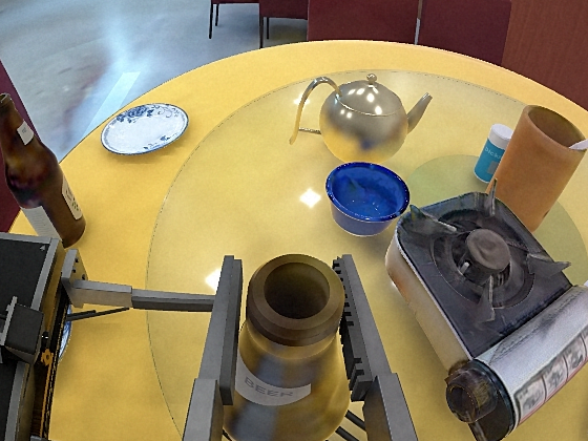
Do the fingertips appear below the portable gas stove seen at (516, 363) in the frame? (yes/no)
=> No.
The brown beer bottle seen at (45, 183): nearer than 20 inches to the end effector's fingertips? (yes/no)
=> yes
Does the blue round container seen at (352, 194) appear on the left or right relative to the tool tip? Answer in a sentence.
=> I'm going with right.
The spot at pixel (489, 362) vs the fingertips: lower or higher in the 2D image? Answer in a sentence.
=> In the 2D image, the spot at pixel (489, 362) appears lower than the fingertips.
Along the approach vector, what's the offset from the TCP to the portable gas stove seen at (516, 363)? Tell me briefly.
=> Roughly 0.7 inches.
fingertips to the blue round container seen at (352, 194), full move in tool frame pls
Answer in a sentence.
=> It's 4.1 inches to the right, 5.3 inches down and 11.8 inches forward in the gripper's frame.
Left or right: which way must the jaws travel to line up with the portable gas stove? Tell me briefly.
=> Right, that's it.
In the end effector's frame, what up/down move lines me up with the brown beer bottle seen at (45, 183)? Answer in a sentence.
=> The TCP, moving up or down in the gripper frame to center on the brown beer bottle seen at (45, 183), needs to go 3.0 inches down.
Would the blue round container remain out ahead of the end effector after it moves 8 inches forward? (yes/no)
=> yes
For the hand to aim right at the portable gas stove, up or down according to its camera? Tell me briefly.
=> Down in the wrist-cam view.
